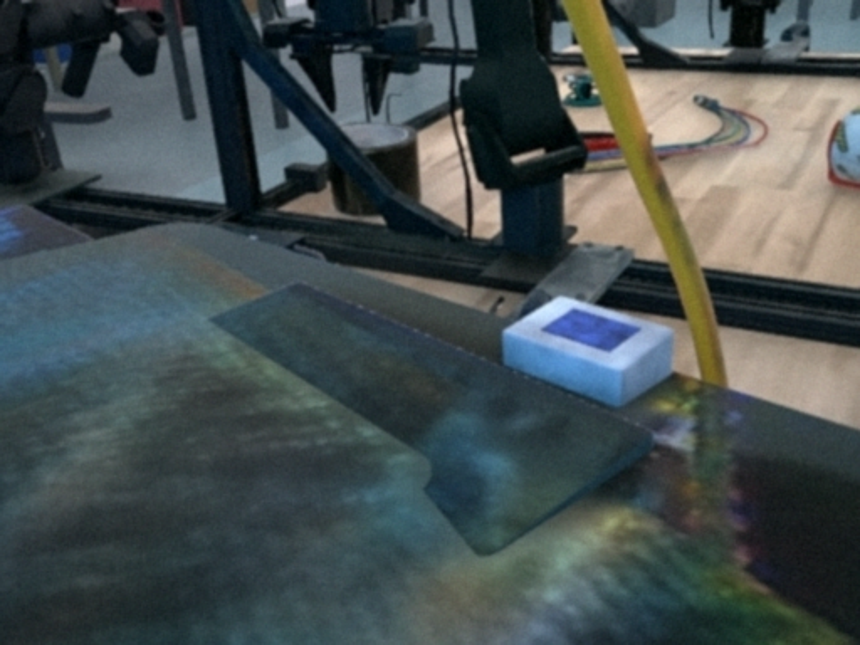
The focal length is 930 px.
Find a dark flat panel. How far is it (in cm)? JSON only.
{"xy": [474, 429], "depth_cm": 29.6}
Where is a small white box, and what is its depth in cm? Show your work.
Location: (640, 346)
Opposite edges: (507, 327), (669, 374)
Apparent span = sqrt((669 - 507)^2 + (374 - 327)^2) = 169 px
Physical span ≈ 6.0 cm
Depth = focal length * physical span / apparent span = 930 * 6.0 / 169 = 33.0 cm
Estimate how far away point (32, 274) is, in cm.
44.1
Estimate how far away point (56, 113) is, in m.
1.972
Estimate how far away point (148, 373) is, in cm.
33.6
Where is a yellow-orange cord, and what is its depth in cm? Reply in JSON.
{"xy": [580, 12], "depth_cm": 26.9}
